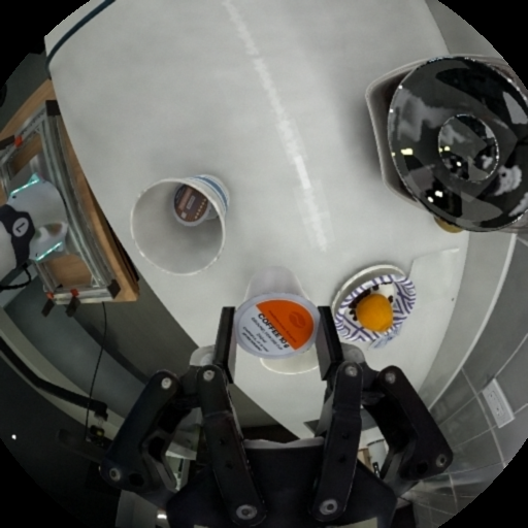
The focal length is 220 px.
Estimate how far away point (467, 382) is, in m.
0.332
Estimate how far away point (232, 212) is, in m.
0.273
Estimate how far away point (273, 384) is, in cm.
50.2
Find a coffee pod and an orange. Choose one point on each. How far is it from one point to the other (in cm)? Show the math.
Coffee pod: at (277, 310), depth ≈ 11.0 cm
Orange: at (372, 314), depth ≈ 29.9 cm
Difference in the image plane ≈ 16.8 cm
Depth difference = 29.9 - 11.0 = 18.9 cm
Distance = √(difference in the image plane² + depth difference²) = √(16.8² + 18.9²) = 25.3 cm
